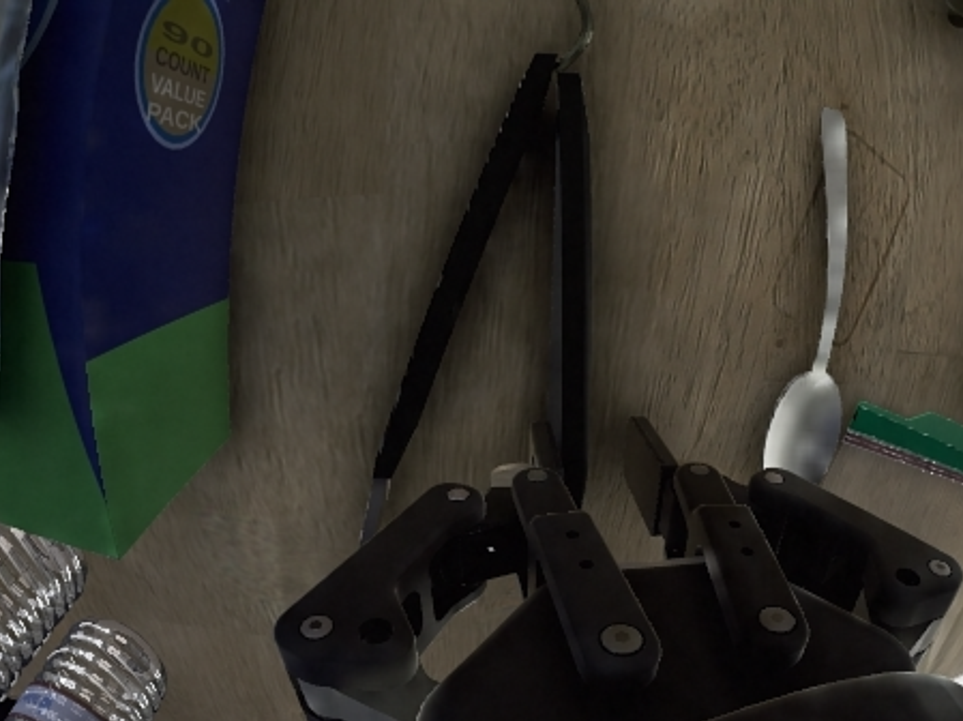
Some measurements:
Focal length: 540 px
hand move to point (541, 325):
1.5 cm left, 3.8 cm up, 0.6 cm forward
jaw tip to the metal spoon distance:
8.4 cm
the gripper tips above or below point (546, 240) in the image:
below
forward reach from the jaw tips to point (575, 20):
0.7 cm
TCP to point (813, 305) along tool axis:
0.9 cm
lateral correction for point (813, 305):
right
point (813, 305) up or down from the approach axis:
up
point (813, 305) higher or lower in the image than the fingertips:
higher
